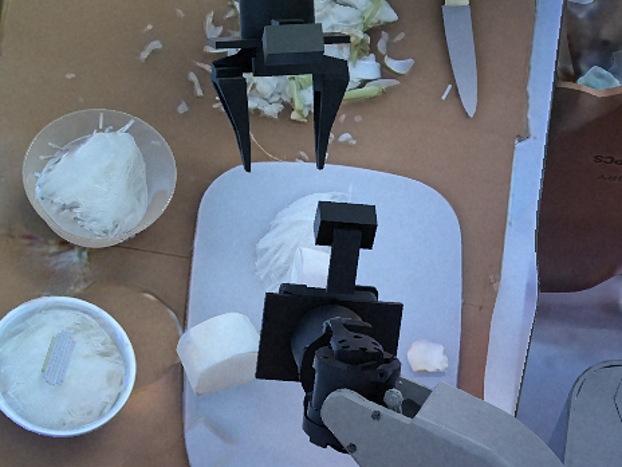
Looking through the camera, the shredded food at column 28, row 348 is about 3.06 m away.
From the lens, the spot at pixel column 366, row 159 is about 3.22 m away.
As far as I can tell, the spot at pixel column 145, row 270 is 3.15 m from the camera.
From the lens, the spot at pixel column 122, row 466 is about 3.08 m away.
Along the camera's viewing axis, the spot at pixel column 345, row 320 is 2.89 m out.
